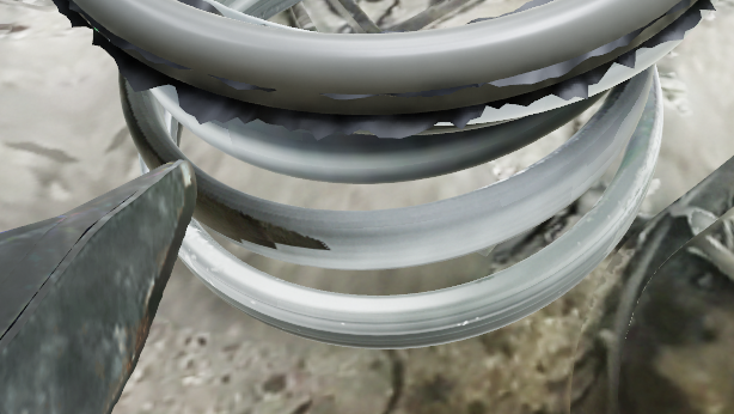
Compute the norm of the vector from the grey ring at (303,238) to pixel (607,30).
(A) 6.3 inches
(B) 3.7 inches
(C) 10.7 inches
A
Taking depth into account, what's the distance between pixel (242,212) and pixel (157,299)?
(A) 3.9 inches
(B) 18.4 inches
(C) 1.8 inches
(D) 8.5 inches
D
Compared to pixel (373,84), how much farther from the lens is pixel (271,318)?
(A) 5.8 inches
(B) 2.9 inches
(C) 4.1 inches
A
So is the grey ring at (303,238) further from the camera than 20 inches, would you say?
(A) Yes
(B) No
B
